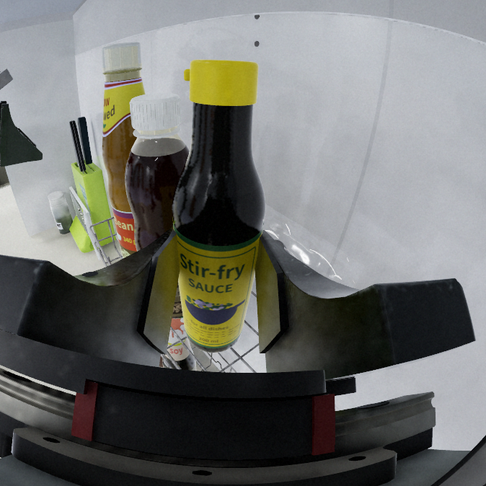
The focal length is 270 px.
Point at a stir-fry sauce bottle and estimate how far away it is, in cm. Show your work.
Position in the image: (211, 249)
Edges: (173, 225), (262, 230)
Size in pixels = √((262 − 173)² + (230 − 225)²) = 89 px
True size ≈ 4.3 cm
Depth = focal length × true size ÷ size in pixels = 270 × 4.3 ÷ 89 = 13.0 cm
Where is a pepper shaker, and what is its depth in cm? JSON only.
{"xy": [63, 208], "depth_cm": 68.8}
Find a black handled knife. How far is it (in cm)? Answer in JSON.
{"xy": [76, 135], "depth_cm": 55.0}
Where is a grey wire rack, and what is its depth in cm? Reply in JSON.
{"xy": [181, 339], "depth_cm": 21.8}
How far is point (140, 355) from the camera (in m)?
0.083
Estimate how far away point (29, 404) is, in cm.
2.6
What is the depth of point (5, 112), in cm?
30.3
